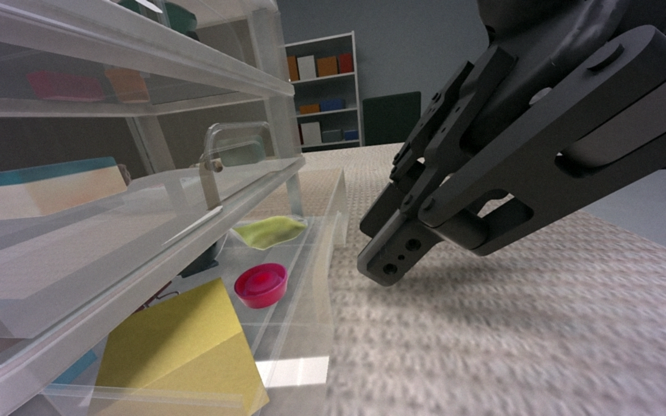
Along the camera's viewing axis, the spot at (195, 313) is 3 inches out.
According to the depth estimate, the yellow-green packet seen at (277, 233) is 7 inches from the camera.
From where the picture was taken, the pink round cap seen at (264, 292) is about 5 inches away.
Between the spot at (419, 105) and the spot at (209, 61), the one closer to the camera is the spot at (209, 61).
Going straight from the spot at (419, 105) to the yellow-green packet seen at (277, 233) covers 70 inches.
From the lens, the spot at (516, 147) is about 2 inches away.
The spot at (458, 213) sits 3 inches from the camera.
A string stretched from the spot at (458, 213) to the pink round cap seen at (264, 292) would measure 4 inches.
